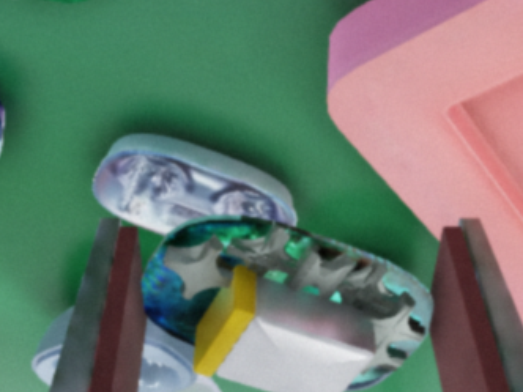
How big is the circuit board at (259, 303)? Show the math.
True size ≈ 5.4 cm
Opposite edges: (143, 272), (417, 346)
Apparent size = sqrt((417 - 143)^2 + (346 - 272)^2) = 284 px
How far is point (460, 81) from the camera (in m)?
0.167
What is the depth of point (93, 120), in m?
0.233
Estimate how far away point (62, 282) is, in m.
0.296
